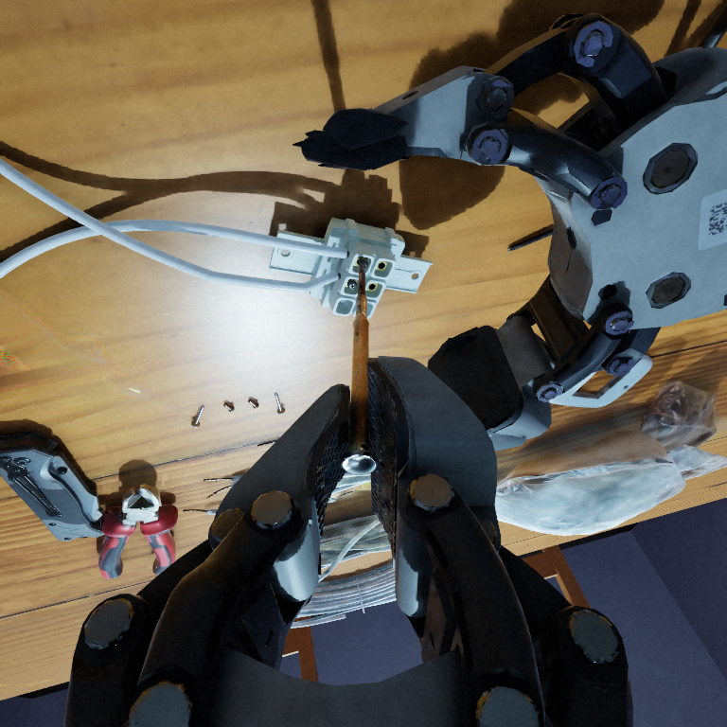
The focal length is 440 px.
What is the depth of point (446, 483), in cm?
7.9
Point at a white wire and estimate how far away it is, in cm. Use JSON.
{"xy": [238, 234], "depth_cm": 17.5}
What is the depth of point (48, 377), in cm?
23.0
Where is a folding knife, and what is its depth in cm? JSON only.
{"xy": [24, 461], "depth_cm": 25.3}
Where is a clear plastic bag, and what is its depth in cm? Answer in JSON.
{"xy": [625, 459], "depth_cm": 35.8}
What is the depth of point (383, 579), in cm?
58.1
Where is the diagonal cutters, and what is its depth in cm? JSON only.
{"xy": [154, 513], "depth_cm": 31.9}
